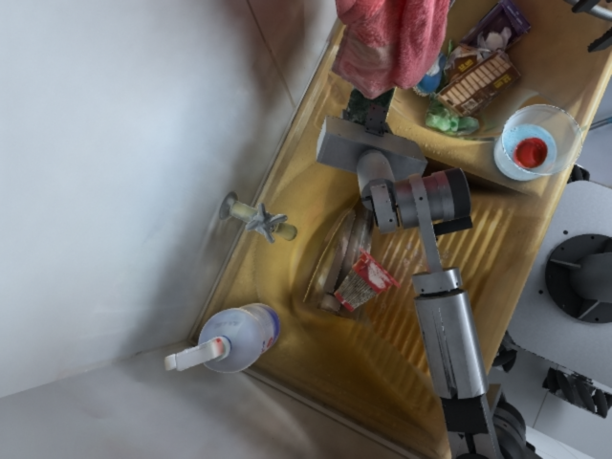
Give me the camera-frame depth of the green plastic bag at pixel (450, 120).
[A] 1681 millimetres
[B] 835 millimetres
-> B
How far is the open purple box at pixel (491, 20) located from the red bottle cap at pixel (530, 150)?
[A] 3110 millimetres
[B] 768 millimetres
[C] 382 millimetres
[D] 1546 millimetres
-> C
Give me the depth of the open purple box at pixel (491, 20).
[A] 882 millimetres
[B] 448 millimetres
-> A
